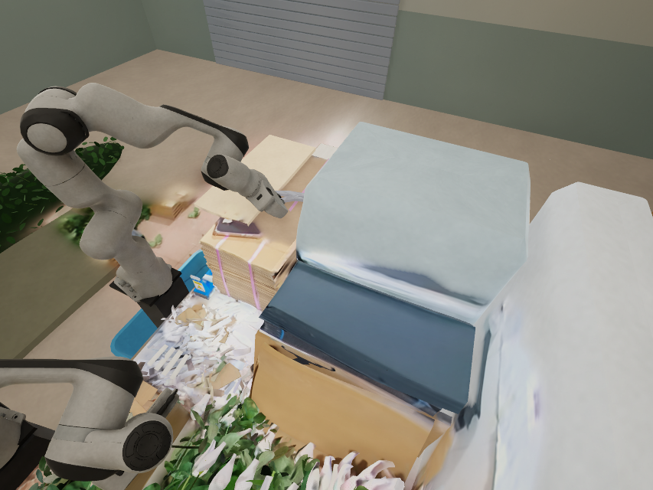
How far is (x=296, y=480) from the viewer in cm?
79.4

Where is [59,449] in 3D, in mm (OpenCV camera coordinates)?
(-408, 312, 477)

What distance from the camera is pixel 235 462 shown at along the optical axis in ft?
2.756

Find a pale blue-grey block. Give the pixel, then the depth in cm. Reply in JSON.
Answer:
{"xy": [456, 207], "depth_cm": 73.2}

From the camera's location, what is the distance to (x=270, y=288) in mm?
1034

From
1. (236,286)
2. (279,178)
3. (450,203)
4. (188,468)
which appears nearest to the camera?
(450,203)

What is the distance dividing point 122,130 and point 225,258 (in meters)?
0.448

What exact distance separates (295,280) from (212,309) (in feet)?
1.448

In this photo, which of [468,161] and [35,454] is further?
[35,454]

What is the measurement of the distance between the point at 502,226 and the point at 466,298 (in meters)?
0.213

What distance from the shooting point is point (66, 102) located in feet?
2.361

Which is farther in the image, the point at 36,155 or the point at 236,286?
the point at 236,286

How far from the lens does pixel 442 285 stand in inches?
31.90

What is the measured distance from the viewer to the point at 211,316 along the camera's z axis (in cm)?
114.0

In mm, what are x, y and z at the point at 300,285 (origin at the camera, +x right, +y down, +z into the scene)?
(-73, 115, 883)

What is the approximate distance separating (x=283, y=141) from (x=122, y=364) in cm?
108.1

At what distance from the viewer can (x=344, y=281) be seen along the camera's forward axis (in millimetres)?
896

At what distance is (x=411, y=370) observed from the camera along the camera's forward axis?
0.738 meters
